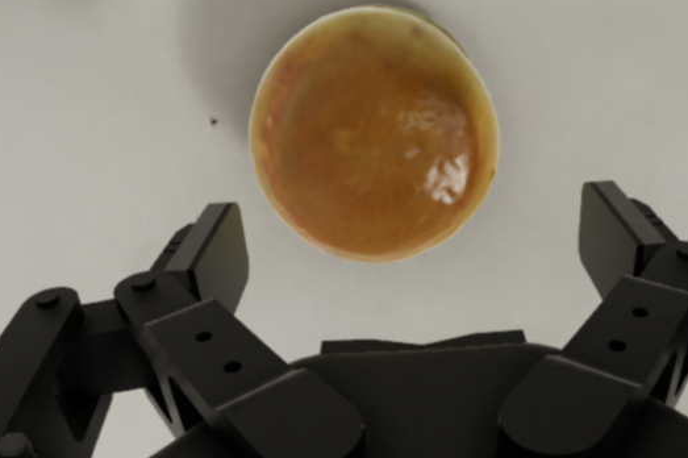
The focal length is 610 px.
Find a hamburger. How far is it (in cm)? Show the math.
Pixel: (362, 179)
Edges: (304, 27), (440, 244)
Apparent span = √((440 − 304)² + (244 − 27)²) = 256 px
True span ≈ 8.2 cm
Distance = focal length × true span / apparent span = 610 × 8.2 / 256 = 19.5 cm
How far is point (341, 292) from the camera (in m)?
0.270
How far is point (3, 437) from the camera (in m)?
0.067
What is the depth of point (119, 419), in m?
0.305
